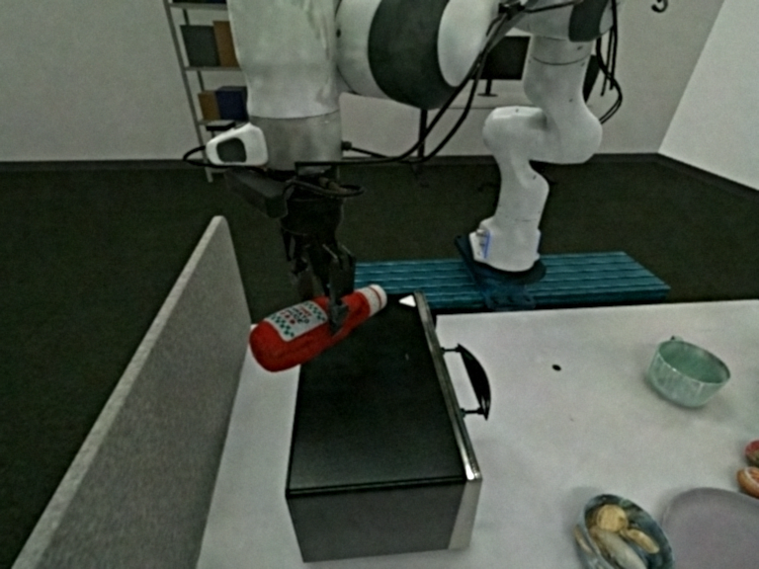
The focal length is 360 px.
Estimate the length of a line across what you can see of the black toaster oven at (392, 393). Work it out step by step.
Physical size ~ 41.2 cm
Opposite edges: (376, 555), (403, 292)
Size in the image = sqrt((403 - 376)**2 + (555 - 292)**2) = 264 px
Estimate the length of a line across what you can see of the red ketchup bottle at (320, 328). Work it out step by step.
Physical size ~ 6.6 cm
Opposite edges: (309, 301), (328, 346)
Size in the image = sqrt((328 - 309)**2 + (346 - 301)**2) = 49 px
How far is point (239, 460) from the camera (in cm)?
64.7
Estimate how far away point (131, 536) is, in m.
0.367
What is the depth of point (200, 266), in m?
0.598
